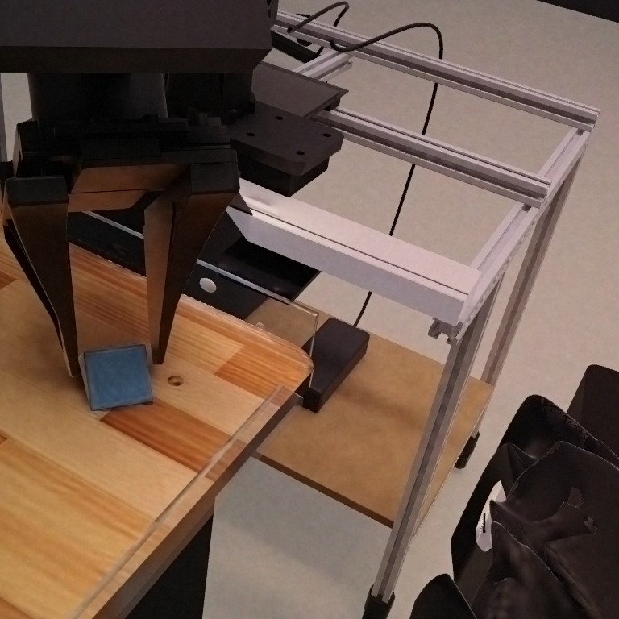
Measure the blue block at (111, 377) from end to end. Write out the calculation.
True size ≈ 3.1 cm
Edge pixels: (83, 382), (149, 372)
Size in the image = √((149 - 83)² + (382 - 372)²) = 67 px
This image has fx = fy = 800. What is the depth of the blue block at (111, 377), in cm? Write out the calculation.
Depth = focal length × true size / size in the image = 800 × 3.1 / 67 = 37.0 cm
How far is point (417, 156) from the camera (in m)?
0.69
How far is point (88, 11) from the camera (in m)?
0.25
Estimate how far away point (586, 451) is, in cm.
39.3
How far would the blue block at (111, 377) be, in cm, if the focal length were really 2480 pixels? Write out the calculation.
Depth = focal length × true size / size in the image = 2480 × 3.1 / 67 = 114.7 cm
